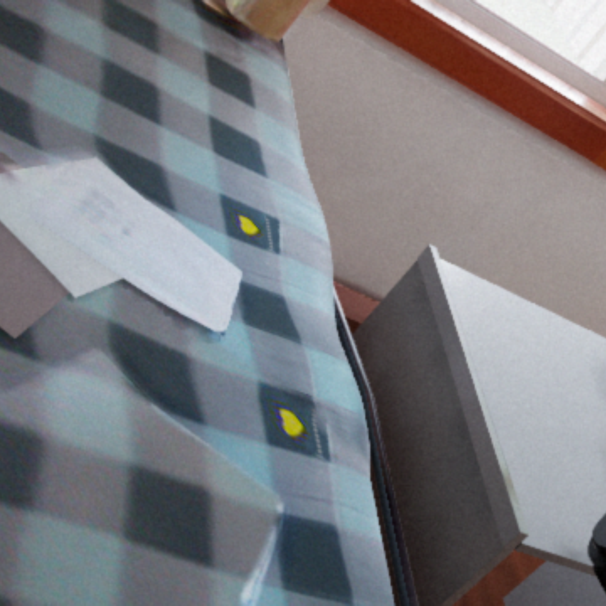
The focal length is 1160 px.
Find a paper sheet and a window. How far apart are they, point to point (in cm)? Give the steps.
Paper sheet: at (71, 206), depth ≈ 155.5 cm
Window: at (460, 53), depth ≈ 263.2 cm
Offset in the image plane ≈ 75.9 cm
Depth offset = 263.2 − 155.5 = 107.7 cm
Distance = √(offset in the image plane² + depth offset²) = √(75.9² + 107.7²) = 131.8 cm
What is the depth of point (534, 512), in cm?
156.2
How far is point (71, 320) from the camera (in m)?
1.395
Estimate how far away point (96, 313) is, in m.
1.434
